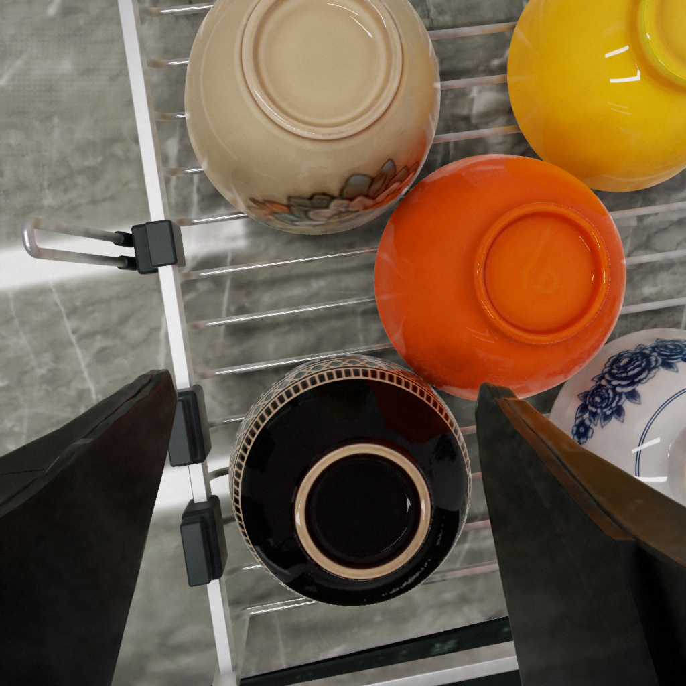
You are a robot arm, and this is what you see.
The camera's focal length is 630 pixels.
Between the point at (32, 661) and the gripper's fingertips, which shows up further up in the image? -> the gripper's fingertips
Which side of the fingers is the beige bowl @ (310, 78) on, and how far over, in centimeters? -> left: 0.8
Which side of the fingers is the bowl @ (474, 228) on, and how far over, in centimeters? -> right: 5.6
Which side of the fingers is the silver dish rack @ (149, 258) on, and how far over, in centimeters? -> left: 7.7
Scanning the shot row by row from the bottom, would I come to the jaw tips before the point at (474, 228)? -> yes
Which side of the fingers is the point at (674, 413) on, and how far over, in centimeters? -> right: 14.5
